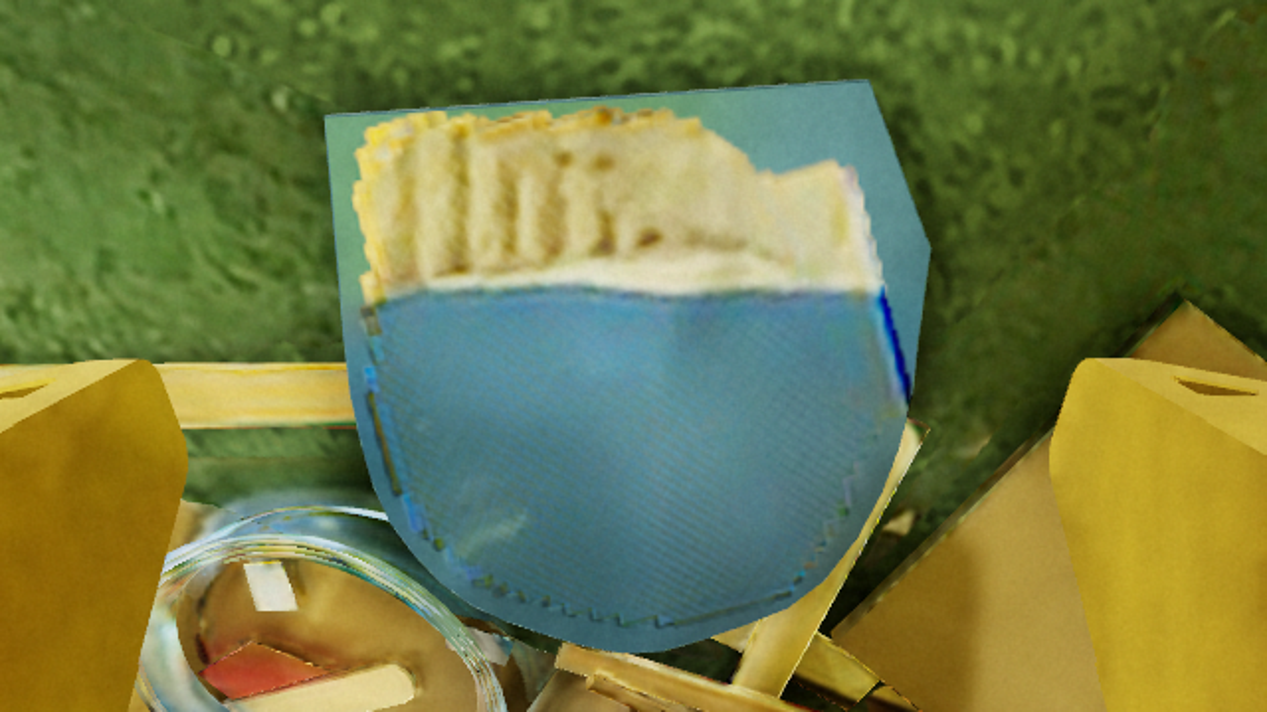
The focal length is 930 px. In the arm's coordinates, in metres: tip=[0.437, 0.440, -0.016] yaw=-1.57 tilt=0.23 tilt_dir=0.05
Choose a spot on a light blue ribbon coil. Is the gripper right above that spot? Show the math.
Light blue ribbon coil: at (163, 673)
Going straight down, the gripper lands at: (625, 290)
Offset right in the picture ≈ -0.076 m
Offset up in the picture ≈ -0.069 m
Picture right, in the arm's axes = (cos(yaw), sin(yaw)) = (cos(-1.57), sin(-1.57)) = (0.001, -1.000)
Picture up, in the arm's axes = (-sin(yaw), cos(yaw)) = (1.000, 0.001)
Move = offset right * picture right + offset up * picture up = -0.076 * (0.001, -1.000) + (-0.069) * (1.000, 0.001) = (-0.069, 0.076) m
New position = tip + move = (0.437, 0.440) + (-0.069, 0.076) = (0.368, 0.516) m
Length of the move = sqrt((-0.069)^2 + 0.076^2) = 0.103 m
Lined up (within 0.02 m)? 0.103 >= 0.02, so no
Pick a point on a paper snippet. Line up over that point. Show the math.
Paper snippet: at (274, 574)
Going straight down, the gripper lands at: (625, 290)
Offset right in the picture ≈ -0.057 m
Offset up in the picture ≈ -0.053 m
Picture right, in the arm's axes = (cos(yaw), sin(yaw)) = (cos(-1.57), sin(-1.57)) = (0.001, -1.000)
Picture up, in the arm's axes = (-sin(yaw), cos(yaw)) = (1.000, 0.001)
Move = offset right * picture right + offset up * picture up = -0.057 * (0.001, -1.000) + (-0.053) * (1.000, 0.001) = (-0.053, 0.057) m
New position = tip + move = (0.437, 0.440) + (-0.053, 0.057) = (0.384, 0.497) m
Length of the move = sqrt((-0.053)^2 + 0.057^2) = 0.078 m
Lined up to begin with (within 0.02 m)? 0.078 >= 0.02, so no
